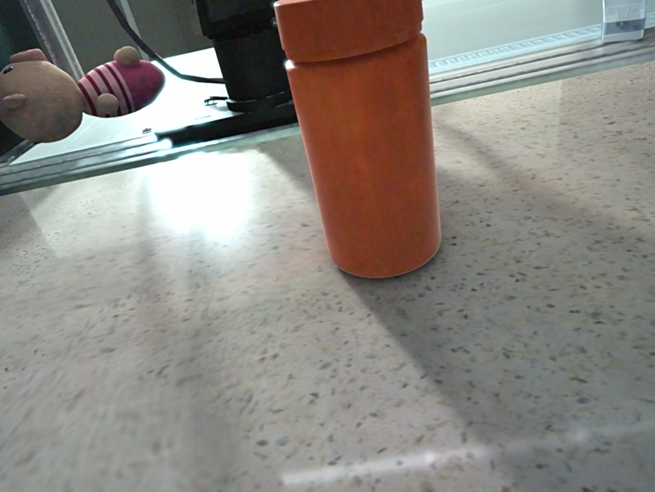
Question: I'd like to know how much farther the translucent plastic container at pixel (614, 17) is than the surface at (583, 105) from where the camera is. Measure in mm.
Answer: Estimated 102 mm.

Question: For this image, determine the depth of the surface at (628, 390). Measure in mm.
Answer: Around 135 mm.

Question: Where along the depth axis is the orange cylindrical pill container at pixel (361, 135), counting from the camera, in mm?
Answer: Estimated at 164 mm.

